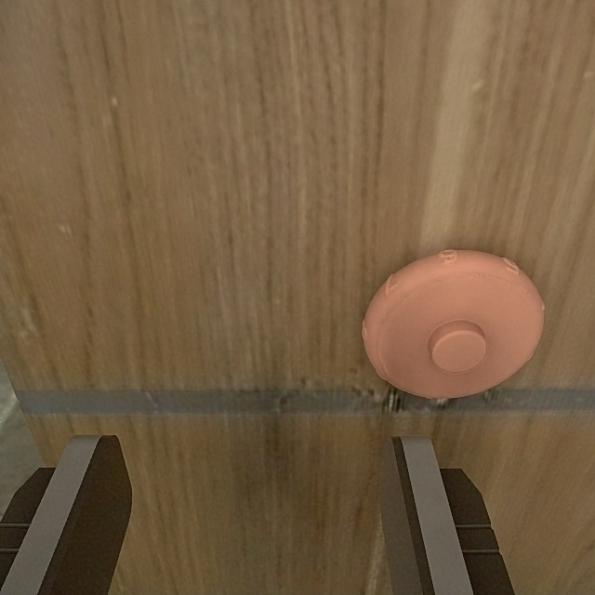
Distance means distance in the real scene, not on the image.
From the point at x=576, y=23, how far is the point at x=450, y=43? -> Approximately 45 mm.
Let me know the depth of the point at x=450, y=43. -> The point at x=450, y=43 sits about 205 mm away.
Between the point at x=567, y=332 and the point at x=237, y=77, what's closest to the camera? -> The point at x=237, y=77 is closer.
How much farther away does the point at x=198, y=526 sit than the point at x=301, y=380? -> That's about 80 mm.
